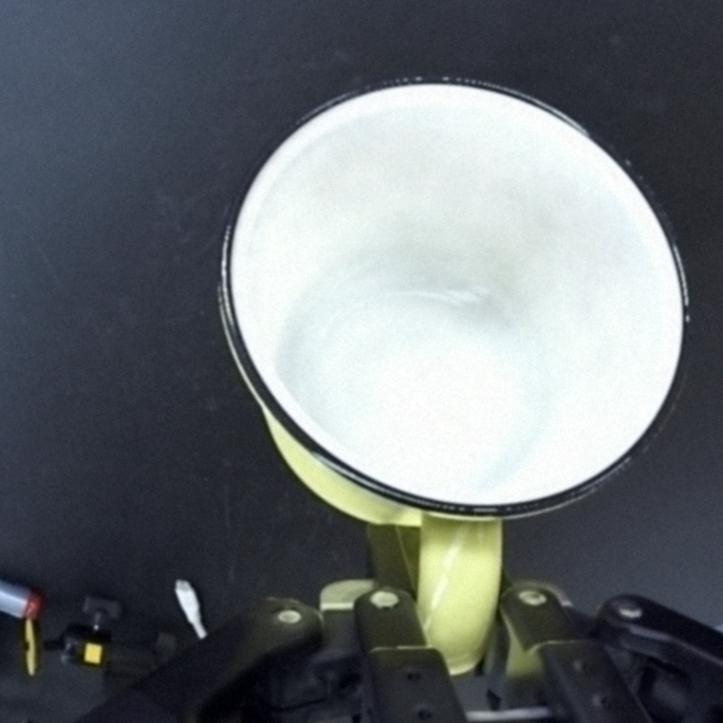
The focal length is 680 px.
The yellow mug located at column 455, row 216 nearer to the lens than the point at column 109, row 382? (Y/N)
Y.
How far off is the point at column 266, row 296 from whoever took this picture in m? Use a full sentence.
The camera is separated from the point at column 266, row 296 by 0.159 meters.
So how far away from us is the point at column 65, row 23 in this picture in m? Use a full sentence.
The camera sees the point at column 65, row 23 at a depth of 0.194 meters.
How far does the point at column 125, row 562 lie from the point of view of this shot in m? Use a full sentence.
Along the camera's viewing axis, the point at column 125, row 562 is 0.350 meters out.
